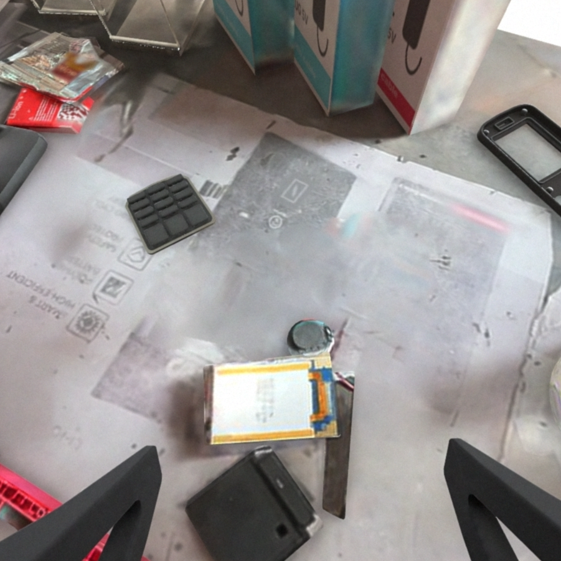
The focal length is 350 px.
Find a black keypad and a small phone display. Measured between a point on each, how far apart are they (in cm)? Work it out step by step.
Black keypad: pixel (171, 197), depth: about 21.4 cm
Small phone display: pixel (296, 403), depth: about 16.7 cm
Offset across the image: about 13.5 cm
Depth offset = 21.4 - 16.7 = 4.7 cm
Distance = sqrt(offset across the image^2 + depth offset^2) = sqrt(13.5^2 + 4.7^2) = 14.3 cm
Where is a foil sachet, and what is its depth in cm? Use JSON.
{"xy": [52, 77], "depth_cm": 24.2}
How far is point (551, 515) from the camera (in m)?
0.066
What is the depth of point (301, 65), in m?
0.247
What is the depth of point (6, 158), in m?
0.219
